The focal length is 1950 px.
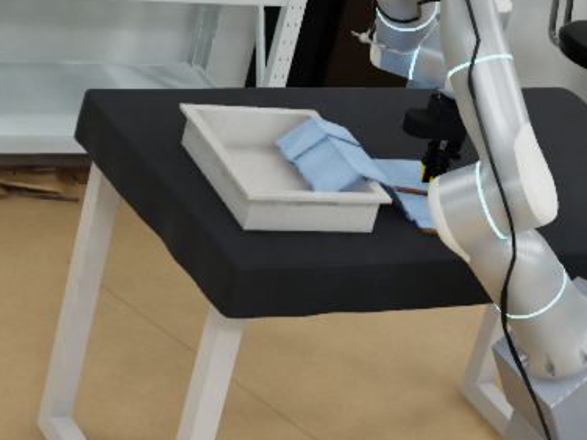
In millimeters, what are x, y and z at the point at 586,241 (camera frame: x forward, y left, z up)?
(3647, -545, -39)

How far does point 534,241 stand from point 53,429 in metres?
1.320

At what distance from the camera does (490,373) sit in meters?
4.541

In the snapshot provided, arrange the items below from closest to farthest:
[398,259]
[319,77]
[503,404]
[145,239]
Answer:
[398,259] < [503,404] < [145,239] < [319,77]

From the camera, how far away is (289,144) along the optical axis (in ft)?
11.830

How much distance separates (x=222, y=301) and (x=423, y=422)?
4.155 feet

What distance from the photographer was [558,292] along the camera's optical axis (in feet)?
10.164

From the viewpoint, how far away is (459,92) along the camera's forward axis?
9.798 ft

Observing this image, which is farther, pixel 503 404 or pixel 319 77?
pixel 319 77

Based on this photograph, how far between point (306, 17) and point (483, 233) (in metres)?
2.529

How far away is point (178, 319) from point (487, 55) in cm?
177.5

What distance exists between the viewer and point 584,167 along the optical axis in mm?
3964

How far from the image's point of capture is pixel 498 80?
9.723ft

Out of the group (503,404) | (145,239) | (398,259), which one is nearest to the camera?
(398,259)

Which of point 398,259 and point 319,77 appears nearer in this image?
point 398,259

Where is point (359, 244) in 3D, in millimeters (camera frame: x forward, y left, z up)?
(3412, -116, -42)

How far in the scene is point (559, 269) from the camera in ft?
10.181

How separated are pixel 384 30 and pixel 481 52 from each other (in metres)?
0.345

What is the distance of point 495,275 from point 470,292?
0.469 metres

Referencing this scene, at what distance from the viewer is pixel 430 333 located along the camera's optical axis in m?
4.813

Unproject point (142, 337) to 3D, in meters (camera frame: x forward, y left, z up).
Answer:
(4.466, 0.345, -0.270)

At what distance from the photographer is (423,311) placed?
490.7 cm
